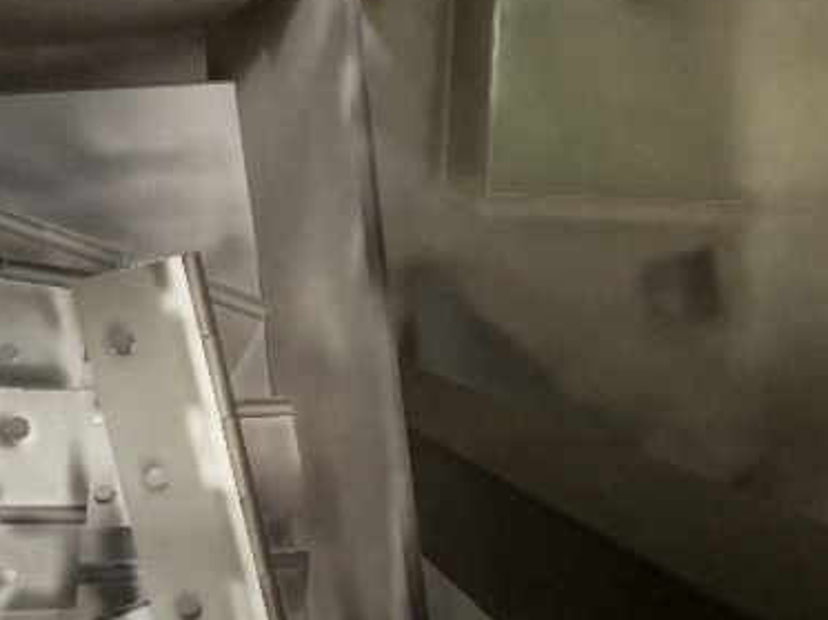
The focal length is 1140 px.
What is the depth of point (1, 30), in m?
0.185
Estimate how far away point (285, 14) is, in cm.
16.3
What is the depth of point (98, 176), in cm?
20.0
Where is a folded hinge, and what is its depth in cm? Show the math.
Position in the image: (172, 363)
Opposite edges: (120, 484), (246, 452)
Apparent size = sqrt((246 - 120)^2 + (484 - 452)^2) = 130 px
Real size ≈ 2.2 cm
Depth = focal length * real size / apparent size = 1140 * 2.2 / 130 = 19.3 cm
